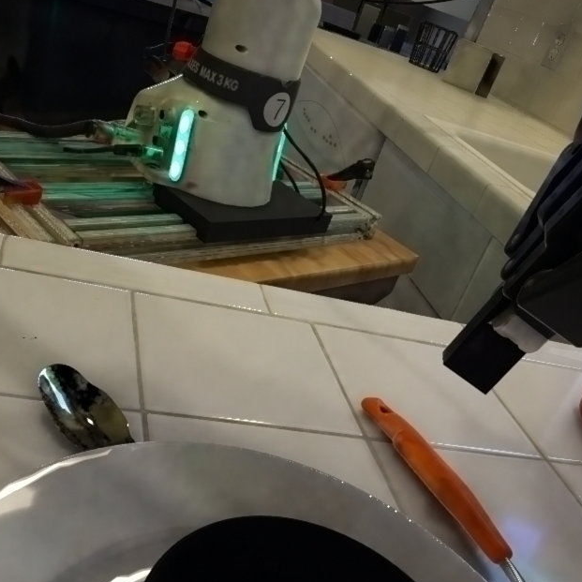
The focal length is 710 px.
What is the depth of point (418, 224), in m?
1.159
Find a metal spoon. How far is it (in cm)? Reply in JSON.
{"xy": [83, 411], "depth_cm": 28.9}
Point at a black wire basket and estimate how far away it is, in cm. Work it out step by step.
Location: (415, 63)
Edge pixels: (415, 41), (448, 53)
Size in pixels = √((448 − 415)² + (53 − 41)²) = 35 px
True size ≈ 10.5 cm
Distance = focal length × true size / size in pixels = 710 × 10.5 / 35 = 213.0 cm
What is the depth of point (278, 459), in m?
0.272
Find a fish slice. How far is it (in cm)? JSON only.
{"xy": [461, 499], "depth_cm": 30.4}
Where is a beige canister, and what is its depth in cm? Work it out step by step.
Location: (466, 61)
Edge pixels: (457, 87), (476, 44)
Size in pixels = √((476 − 457)² + (87 − 44)²) = 47 px
True size ≈ 12.1 cm
Distance = focal length × true size / size in pixels = 710 × 12.1 / 47 = 182.8 cm
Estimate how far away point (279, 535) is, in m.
0.214
